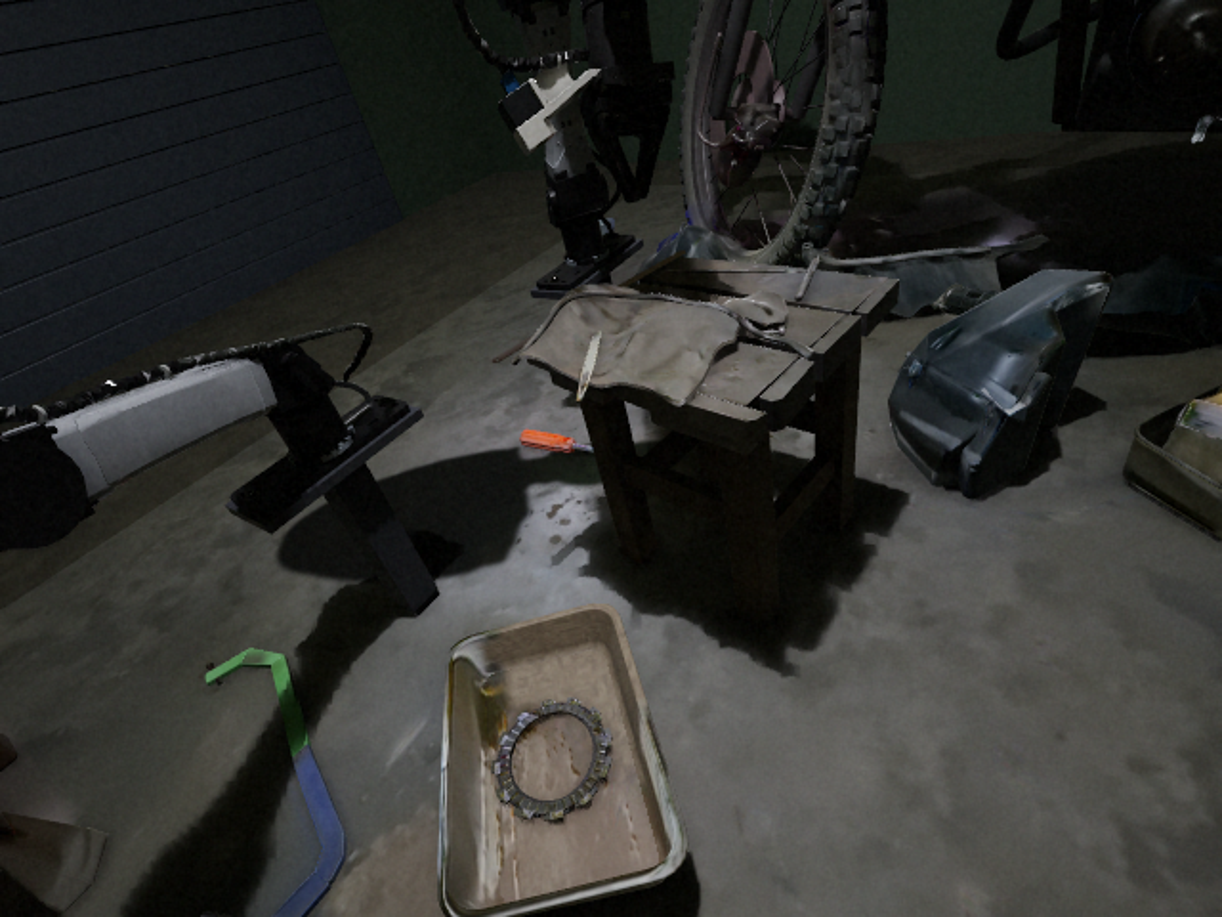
I'm curious how wide the dark motorcycle shell is. Report lengths in centimetres. Reply in plain English.
20.0 centimetres wide.
Please compare the crumpled grey-beige sheet and the low wooden stool near [745, 417] and say which is nearer to the camera. Reply in plain English.
The low wooden stool, it seems.
